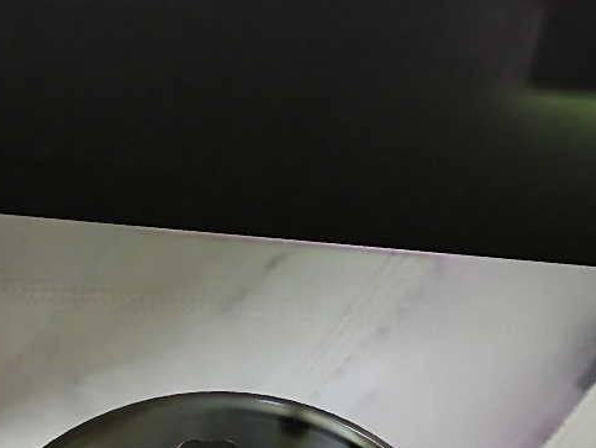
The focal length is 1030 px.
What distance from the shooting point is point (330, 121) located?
147.5 cm

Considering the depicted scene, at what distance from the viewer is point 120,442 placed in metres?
0.184

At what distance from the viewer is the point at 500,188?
1.527 meters

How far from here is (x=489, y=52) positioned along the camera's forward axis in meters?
1.391

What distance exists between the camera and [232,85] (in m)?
1.449

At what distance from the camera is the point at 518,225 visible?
1567 millimetres

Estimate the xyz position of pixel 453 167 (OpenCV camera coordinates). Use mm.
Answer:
(222, -81, 1510)

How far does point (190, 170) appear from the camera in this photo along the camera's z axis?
1547 mm

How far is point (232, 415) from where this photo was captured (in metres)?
0.187

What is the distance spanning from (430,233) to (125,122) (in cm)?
48.8

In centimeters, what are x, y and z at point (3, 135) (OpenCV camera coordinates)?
(-44.3, -13.4, 153.0)

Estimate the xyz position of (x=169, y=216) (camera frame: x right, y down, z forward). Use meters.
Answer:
(-0.201, -0.011, 1.605)

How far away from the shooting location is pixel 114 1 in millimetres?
1380
